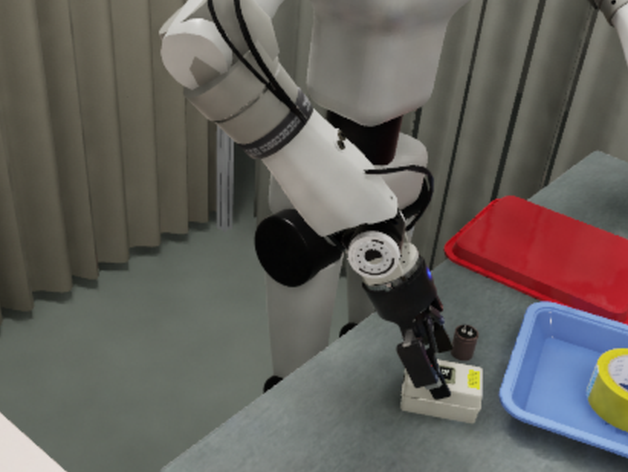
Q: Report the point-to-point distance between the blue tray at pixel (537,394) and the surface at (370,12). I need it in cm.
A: About 55.1 centimeters
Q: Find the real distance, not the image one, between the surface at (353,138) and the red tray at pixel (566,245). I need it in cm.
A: About 39.8 centimeters
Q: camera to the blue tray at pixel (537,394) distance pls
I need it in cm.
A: About 98.1 centimeters
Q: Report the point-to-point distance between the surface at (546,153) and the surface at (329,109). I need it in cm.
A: About 81.8 centimeters
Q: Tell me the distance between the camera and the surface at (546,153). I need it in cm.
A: About 181.7 centimeters
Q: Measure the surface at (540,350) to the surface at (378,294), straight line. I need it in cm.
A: About 33.8 centimeters
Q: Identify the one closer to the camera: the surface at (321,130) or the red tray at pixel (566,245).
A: The surface at (321,130)
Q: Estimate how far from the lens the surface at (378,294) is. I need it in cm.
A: About 84.4 centimeters
